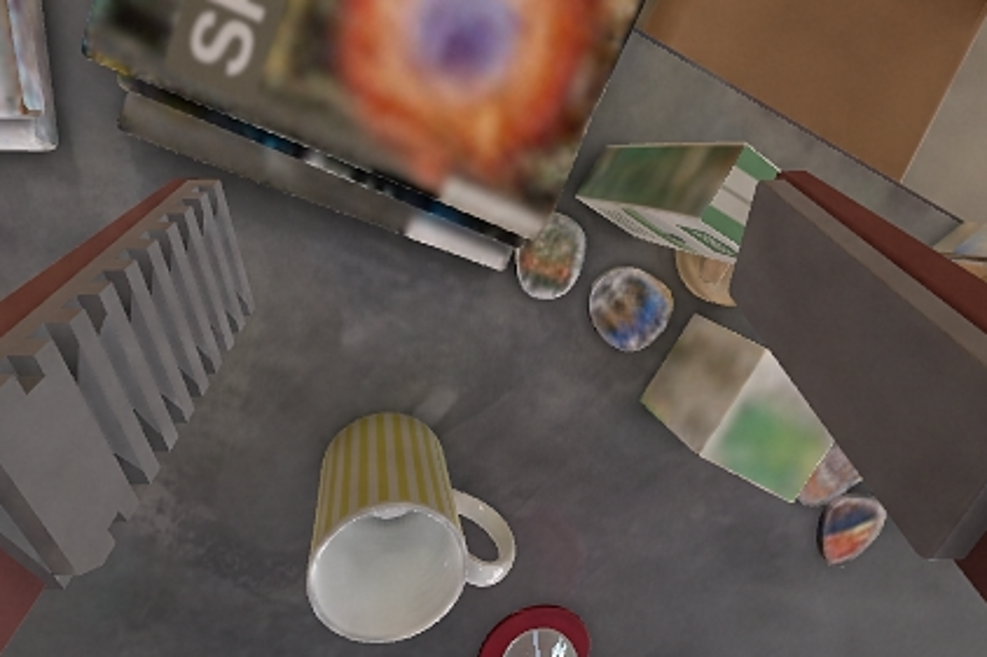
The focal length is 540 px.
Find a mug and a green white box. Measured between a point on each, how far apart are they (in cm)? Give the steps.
Mug: at (384, 564), depth ≈ 31.8 cm
Green white box: at (691, 386), depth ≈ 34.7 cm
Gap across the image ≈ 21.6 cm
Depth gap = 34.7 − 31.8 = 2.9 cm
Distance = √(gap across the image² + depth gap²) = √(21.6² + 2.9²) = 21.8 cm
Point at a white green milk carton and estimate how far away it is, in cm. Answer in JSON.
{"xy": [702, 197], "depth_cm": 22.4}
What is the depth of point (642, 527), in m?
0.408
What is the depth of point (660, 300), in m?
0.365
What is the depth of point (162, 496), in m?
0.329
